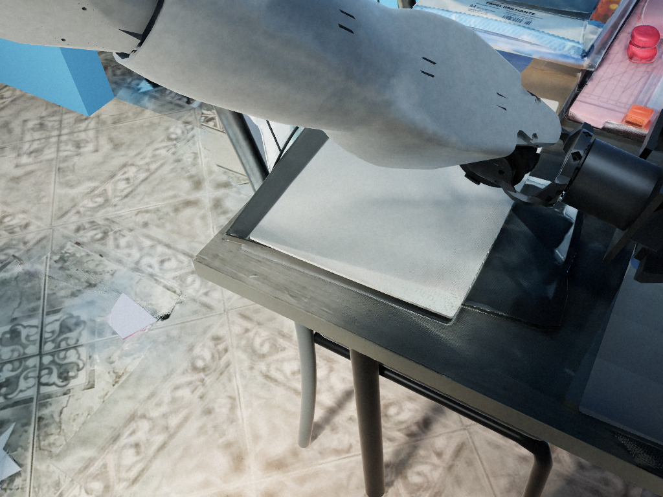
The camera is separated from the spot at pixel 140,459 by 1.332 metres.
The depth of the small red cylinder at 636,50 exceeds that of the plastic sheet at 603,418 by 0.288 metres.
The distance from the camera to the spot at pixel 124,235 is 1.774 metres.
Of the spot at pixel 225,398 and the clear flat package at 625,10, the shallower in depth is the clear flat package at 625,10.
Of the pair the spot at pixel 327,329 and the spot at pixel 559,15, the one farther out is the spot at pixel 559,15.
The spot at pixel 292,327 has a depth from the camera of 1.523 metres.
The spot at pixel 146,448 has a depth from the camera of 1.347 metres.
